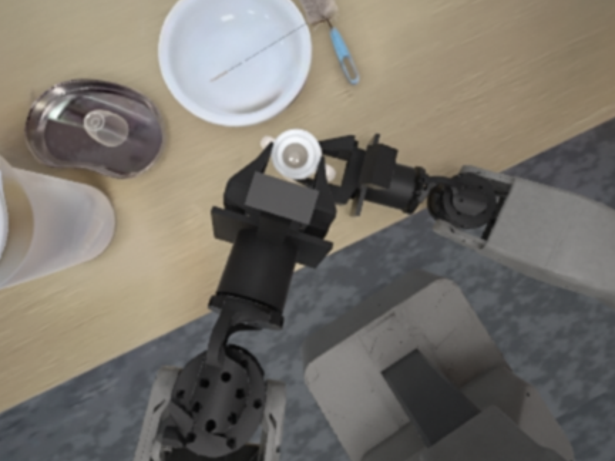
**how wide would u say the white collar at x=296, y=137 is
Answer in cm. Digits only.**
4.8

**Compute the depth of the steel kidney tray at x=63, y=138 in camera coordinates. Answer in cm. Digits only.**
49.2

